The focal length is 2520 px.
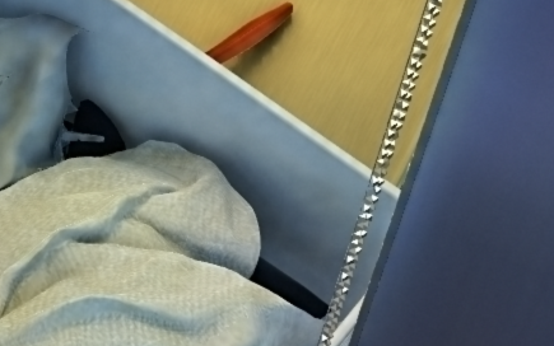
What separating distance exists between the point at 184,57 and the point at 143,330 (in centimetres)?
17.8

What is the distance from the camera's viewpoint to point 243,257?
52.68 inches

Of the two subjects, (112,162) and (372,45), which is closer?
(112,162)

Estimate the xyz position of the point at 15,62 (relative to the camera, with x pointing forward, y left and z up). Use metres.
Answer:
(1.396, 0.144, 0.061)

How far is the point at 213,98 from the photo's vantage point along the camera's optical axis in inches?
53.42

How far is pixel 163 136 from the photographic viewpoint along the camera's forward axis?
1.411m

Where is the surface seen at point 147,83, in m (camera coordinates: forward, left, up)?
(1.386, 0.071, 0.049)

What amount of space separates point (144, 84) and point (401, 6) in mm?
256

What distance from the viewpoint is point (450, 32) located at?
158.2cm

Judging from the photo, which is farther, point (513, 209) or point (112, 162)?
point (112, 162)

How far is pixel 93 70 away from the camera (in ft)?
4.622

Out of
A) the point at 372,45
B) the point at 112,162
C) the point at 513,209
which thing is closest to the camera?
the point at 513,209

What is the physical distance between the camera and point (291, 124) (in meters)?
1.331

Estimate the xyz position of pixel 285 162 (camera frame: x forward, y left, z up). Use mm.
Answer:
(1354, -5, 6)

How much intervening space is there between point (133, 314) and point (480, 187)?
1.514 ft

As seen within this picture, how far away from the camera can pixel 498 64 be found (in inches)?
29.57

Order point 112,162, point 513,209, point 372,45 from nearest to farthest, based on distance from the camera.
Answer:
point 513,209 → point 112,162 → point 372,45

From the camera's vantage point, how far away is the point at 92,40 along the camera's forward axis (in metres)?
1.390

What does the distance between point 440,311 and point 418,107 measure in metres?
0.684

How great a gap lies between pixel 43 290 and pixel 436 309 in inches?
17.37

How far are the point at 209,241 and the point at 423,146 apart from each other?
0.538 meters

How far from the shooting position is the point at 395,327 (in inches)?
35.06
